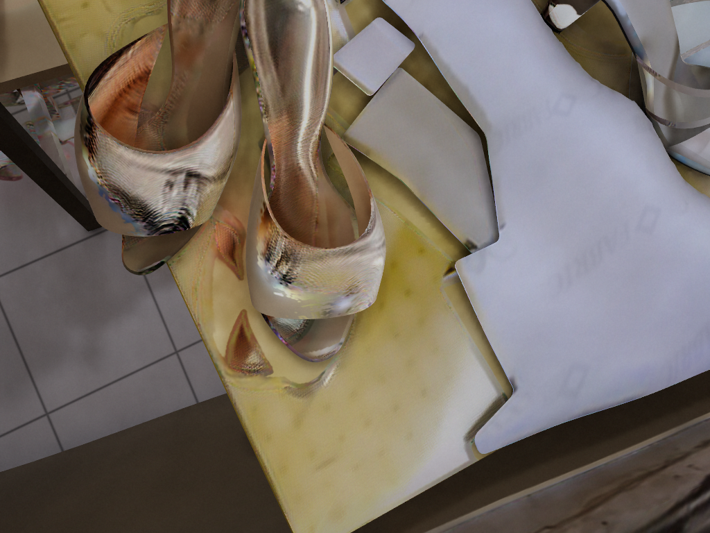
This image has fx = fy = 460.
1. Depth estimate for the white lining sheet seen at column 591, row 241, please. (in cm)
36 cm
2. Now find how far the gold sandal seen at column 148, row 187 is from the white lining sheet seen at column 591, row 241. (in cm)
33 cm
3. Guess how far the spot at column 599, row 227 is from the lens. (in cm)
36 cm
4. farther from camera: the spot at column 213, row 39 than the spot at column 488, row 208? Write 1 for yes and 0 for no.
0
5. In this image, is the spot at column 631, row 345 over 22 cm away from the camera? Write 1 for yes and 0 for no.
1
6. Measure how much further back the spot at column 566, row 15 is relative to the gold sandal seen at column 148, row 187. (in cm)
7 cm
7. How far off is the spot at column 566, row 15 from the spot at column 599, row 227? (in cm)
17 cm
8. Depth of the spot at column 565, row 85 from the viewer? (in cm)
36 cm
